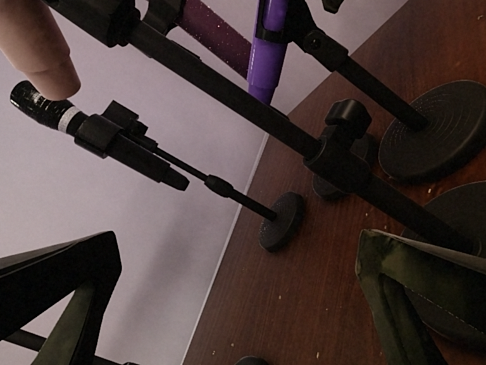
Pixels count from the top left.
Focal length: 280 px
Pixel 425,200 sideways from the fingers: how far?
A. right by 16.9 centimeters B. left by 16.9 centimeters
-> A
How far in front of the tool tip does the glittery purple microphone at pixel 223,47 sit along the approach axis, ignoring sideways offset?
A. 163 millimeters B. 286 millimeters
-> B
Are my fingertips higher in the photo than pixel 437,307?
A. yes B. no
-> A
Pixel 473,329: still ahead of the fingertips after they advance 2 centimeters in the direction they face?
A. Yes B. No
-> A
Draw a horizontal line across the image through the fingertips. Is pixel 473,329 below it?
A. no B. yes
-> B
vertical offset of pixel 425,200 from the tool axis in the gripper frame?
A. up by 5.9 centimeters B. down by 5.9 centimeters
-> B
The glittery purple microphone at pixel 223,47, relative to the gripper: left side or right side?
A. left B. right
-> A
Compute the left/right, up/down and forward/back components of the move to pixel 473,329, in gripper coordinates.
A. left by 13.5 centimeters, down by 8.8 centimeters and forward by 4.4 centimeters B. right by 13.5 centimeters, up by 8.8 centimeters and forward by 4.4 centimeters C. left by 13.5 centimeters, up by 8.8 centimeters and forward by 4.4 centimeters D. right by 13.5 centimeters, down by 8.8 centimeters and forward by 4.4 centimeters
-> D
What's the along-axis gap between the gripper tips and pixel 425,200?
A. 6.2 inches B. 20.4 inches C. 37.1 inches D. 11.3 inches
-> A
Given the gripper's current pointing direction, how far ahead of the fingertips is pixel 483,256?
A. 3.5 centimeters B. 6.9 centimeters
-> B
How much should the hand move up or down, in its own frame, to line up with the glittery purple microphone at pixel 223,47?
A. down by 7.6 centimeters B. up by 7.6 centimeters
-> B
